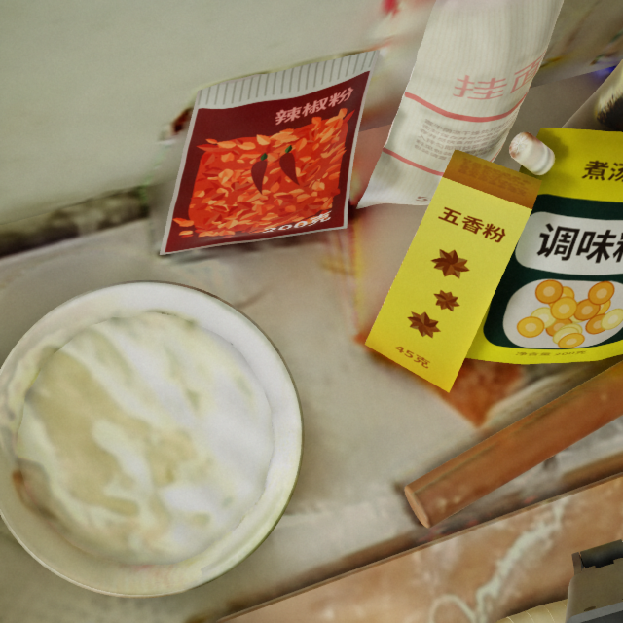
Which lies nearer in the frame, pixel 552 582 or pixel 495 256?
pixel 495 256

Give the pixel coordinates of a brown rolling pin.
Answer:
[466, 489]

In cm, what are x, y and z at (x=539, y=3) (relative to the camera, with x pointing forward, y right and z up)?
(55.5, 10.7, 14.5)

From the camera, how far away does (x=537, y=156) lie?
2.102ft

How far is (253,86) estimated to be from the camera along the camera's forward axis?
630 mm

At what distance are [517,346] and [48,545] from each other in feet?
1.002

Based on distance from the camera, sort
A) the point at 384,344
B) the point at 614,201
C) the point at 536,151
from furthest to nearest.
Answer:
the point at 384,344, the point at 614,201, the point at 536,151

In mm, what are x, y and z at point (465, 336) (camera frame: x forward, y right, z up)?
(702, 92, -15)

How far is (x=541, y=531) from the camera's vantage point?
0.716 m

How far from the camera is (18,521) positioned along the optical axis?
2.183 feet

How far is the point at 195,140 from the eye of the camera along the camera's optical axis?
0.660 meters

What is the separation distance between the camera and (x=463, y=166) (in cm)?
64.1

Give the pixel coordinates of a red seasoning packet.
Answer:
(287, 157)

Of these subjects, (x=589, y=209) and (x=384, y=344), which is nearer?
(x=589, y=209)

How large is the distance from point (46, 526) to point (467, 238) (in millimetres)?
292

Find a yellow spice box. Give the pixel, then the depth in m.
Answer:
(477, 244), 0.657 m

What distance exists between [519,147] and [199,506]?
0.275 metres

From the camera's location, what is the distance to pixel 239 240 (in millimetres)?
748

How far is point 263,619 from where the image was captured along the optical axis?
0.691 m

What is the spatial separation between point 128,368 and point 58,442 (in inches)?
2.33
